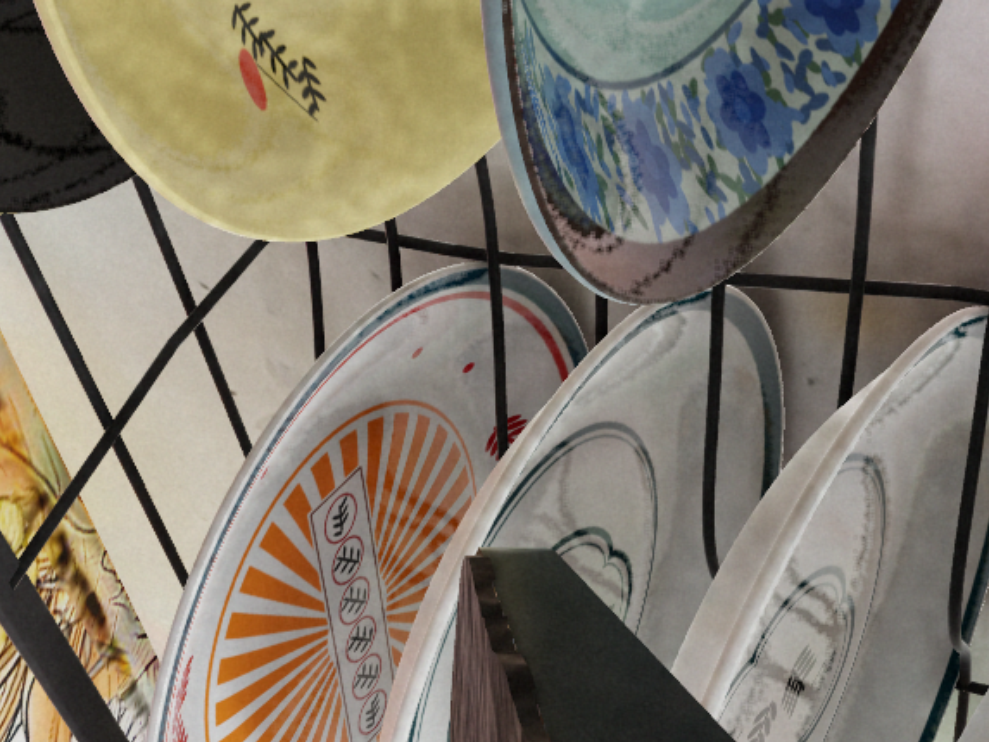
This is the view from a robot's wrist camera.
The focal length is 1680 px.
From the tips of the fingers, how far is it to the surface at <919, 126>?
Answer: 27.3 cm
Under 8.6 cm from my fingertips to the surface at <755, 580>? True or false?
Answer: false
So is the surface at <482, 306> left of the fingers, or right of them?
Answer: right
what's the forward distance to the surface at <482, 306> from the fingertips along the approach axis
Answer: 25.1 cm
